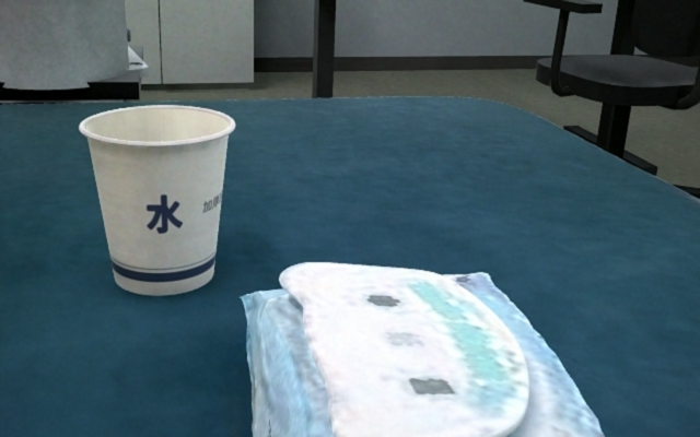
What's the distance from my viewpoint to the white paper cup at 143,158 (m)? Answer in a sentence. -> The photo places the white paper cup at 143,158 at a depth of 0.390 metres.
If I'm looking through this camera, how far away is the spot at 325,318 (m)? Answer in a sentence. -> The distance from the camera to the spot at 325,318 comes out to 0.296 metres.
The spot at 185,222 — depth (m)? Answer in a sentence. -> From the look of it, the spot at 185,222 is 0.410 metres from the camera.
Say the depth of the spot at 306,303. In m, please. Answer in a sentence. -> The distance between the lens and the spot at 306,303 is 0.307 metres.
Camera distance of the spot at 455,406 (m)? Answer in a sentence. -> The spot at 455,406 appears at a camera distance of 0.247 metres.
Answer this for the image: the spot at 82,58 closer to the camera than the spot at 298,362? -> No.
How far are the white paper cup at 143,158 and the spot at 478,377 from each other (m)? Answer in a sentence. -> The distance from the white paper cup at 143,158 to the spot at 478,377 is 0.202 metres.
Estimate the camera's range to the spot at 478,377. In m, please. Answer in a sentence. -> The range from the camera to the spot at 478,377 is 0.263 metres.
